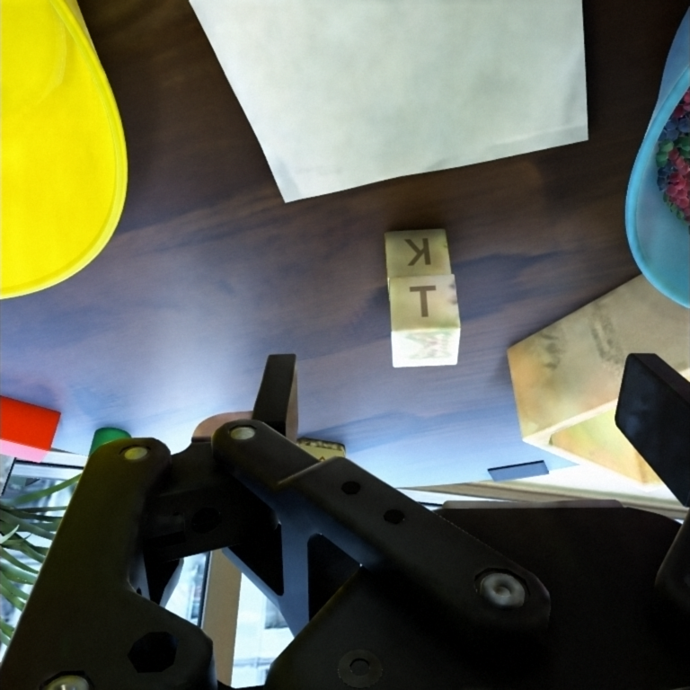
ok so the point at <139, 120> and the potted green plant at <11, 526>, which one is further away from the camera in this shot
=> the potted green plant at <11, 526>
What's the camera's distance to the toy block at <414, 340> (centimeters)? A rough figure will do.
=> roughly 27 cm
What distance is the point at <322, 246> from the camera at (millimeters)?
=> roughly 307 mm
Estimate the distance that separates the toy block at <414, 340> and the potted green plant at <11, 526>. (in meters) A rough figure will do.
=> roughly 0.72 m
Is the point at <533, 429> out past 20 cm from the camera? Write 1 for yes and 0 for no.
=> 1
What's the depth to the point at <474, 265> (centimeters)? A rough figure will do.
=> roughly 32 cm
